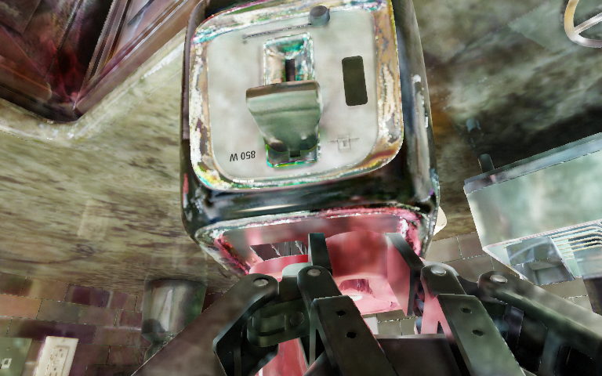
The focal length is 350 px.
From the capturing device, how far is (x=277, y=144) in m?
0.191

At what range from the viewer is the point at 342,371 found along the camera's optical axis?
75 mm

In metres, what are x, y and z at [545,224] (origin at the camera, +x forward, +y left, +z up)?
(0.341, -0.237, -0.035)

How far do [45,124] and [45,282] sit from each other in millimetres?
690

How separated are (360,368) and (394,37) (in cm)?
18.1

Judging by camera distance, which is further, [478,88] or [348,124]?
[478,88]

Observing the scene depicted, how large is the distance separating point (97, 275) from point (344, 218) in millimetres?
896

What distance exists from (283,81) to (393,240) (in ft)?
0.377

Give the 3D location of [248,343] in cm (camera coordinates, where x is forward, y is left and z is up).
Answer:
(12.1, 1.8, -5.4)

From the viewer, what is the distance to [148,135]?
40.3cm

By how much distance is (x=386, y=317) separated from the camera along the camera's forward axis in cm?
74.0

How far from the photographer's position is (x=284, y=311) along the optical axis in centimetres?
11.7

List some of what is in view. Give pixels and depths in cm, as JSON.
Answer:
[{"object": "dish rack", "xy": [504, 207], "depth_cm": 37.0}]

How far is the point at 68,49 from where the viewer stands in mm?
495

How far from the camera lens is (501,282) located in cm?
11.7

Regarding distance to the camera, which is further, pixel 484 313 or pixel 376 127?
pixel 376 127

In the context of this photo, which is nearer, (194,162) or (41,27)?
(194,162)

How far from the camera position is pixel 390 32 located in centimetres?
20.2
